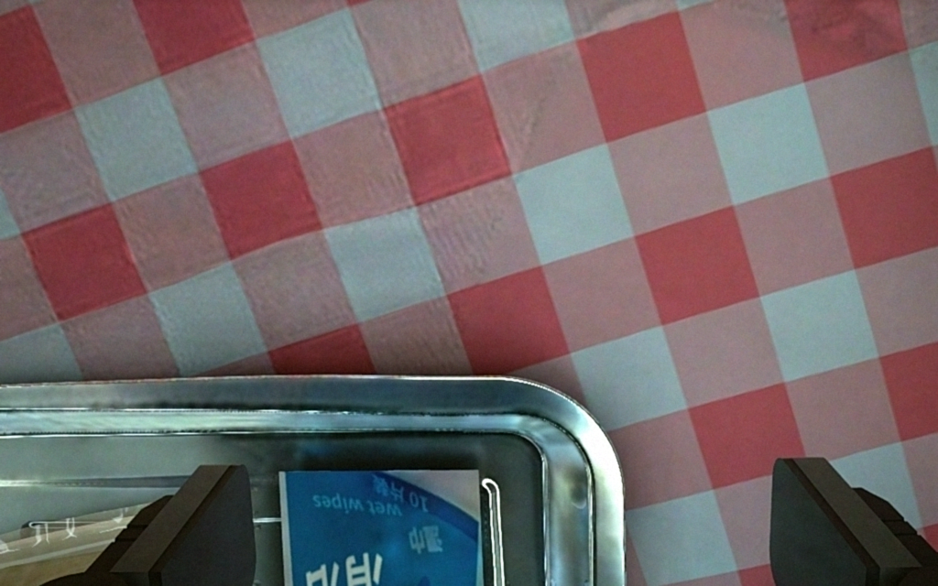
the point at (136,127) in-plane TCP correction	left by 113mm, then up by 59mm
the point at (803,157) lateral offset from jaws	right by 88mm
the point at (474,222) distance (gripper tips)	133mm
the point at (803,157) approach depth from the jaw tips	129mm
the point at (803,157) vertical misalignment, end effector frame	up by 51mm
forward gap from the jaw tips along the gripper's axis to the point at (136,127)	128mm
